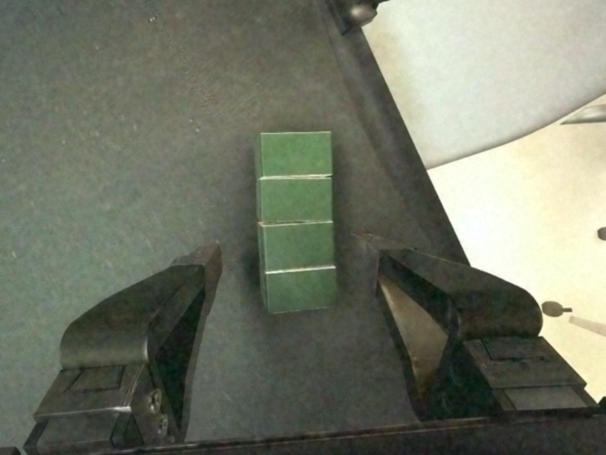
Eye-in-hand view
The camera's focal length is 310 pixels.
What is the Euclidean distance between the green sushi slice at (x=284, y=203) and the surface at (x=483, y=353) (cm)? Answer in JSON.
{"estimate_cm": 9.7}
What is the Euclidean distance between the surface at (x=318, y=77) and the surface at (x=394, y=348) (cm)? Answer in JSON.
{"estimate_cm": 17.9}
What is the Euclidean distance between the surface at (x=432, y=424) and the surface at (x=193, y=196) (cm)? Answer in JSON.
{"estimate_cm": 15.2}
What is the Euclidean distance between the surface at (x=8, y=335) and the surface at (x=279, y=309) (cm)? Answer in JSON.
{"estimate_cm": 15.3}
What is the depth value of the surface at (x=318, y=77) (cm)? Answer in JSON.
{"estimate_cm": 18.3}
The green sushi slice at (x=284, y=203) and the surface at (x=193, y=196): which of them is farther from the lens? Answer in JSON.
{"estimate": "surface at (x=193, y=196)"}
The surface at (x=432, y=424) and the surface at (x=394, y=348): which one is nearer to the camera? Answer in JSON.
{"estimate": "surface at (x=432, y=424)"}
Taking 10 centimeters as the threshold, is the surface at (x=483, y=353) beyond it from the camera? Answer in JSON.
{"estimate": false}
